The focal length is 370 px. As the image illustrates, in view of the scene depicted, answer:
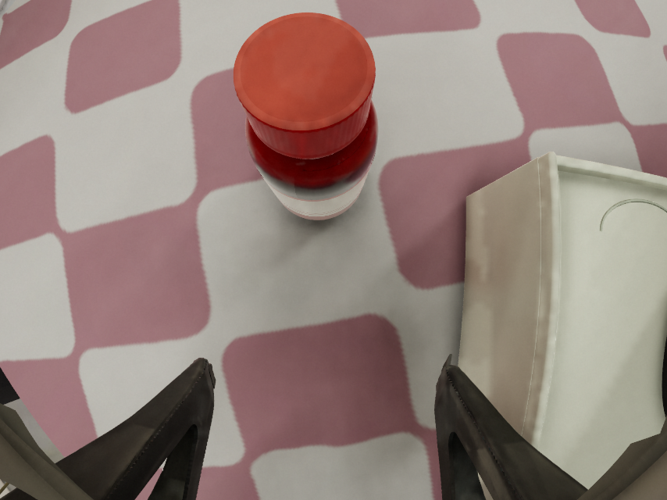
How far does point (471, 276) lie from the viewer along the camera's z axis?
6.34 inches

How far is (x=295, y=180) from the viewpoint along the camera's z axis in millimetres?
101

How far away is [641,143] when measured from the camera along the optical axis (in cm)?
17.6

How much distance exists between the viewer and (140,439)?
0.061m

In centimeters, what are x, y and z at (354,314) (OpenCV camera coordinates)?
(1.0, 3.0, 17.0)

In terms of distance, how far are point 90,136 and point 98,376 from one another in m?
0.136

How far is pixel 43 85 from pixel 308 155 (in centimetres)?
22.5

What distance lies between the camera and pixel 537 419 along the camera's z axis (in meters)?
0.092

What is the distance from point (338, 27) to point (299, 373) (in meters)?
0.146

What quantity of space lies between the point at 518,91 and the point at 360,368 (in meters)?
0.171

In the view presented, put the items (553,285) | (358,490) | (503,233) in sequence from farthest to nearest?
(358,490) → (503,233) → (553,285)

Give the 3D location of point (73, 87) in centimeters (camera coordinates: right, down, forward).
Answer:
(-16.4, -10.1, 17.5)

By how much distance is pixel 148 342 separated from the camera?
0.550 ft

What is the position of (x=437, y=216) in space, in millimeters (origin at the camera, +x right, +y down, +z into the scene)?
(50, -16, 172)

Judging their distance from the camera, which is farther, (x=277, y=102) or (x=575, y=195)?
(x=575, y=195)

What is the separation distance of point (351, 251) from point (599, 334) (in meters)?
0.112

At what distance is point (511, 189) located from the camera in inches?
4.85

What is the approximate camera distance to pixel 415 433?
167 millimetres

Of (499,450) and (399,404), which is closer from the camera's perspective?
(499,450)

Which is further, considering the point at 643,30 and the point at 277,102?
the point at 643,30

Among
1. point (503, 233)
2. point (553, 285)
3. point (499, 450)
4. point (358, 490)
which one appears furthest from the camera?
point (358, 490)

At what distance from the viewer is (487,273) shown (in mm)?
143

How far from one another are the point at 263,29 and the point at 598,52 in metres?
0.239
